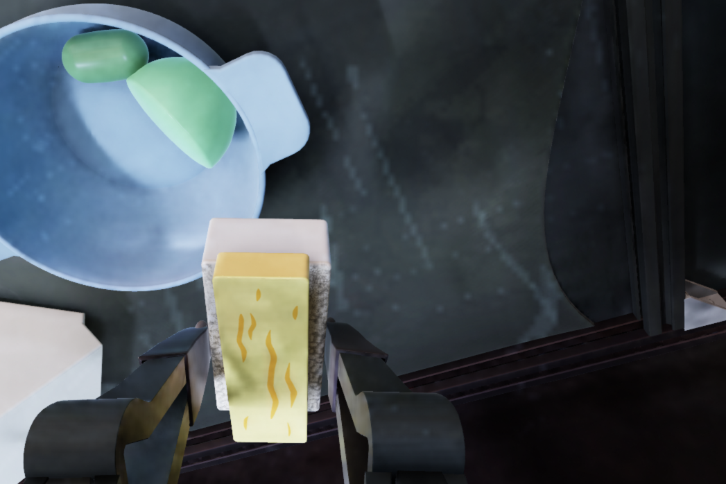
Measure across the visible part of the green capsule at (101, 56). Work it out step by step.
Real size ≈ 3.3 cm
Edges: (62, 61), (148, 51)
Size in the image = √((148 − 62)² + (61 − 51)²) = 87 px
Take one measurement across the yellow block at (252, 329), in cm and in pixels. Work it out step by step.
Real size ≈ 3.6 cm
Edges: (208, 329), (325, 331)
Size in the image = √((325 − 208)² + (331 − 329)²) = 117 px
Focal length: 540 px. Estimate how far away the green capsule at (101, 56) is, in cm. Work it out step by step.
Distance = focal length × real size / size in the image = 540 × 3.3 / 87 = 20.5 cm
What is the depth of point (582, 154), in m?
0.265
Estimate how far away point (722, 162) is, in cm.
26.9
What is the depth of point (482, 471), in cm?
31.9
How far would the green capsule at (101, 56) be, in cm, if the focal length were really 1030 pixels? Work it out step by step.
Distance = focal length × real size / size in the image = 1030 × 3.3 / 87 = 39.1 cm
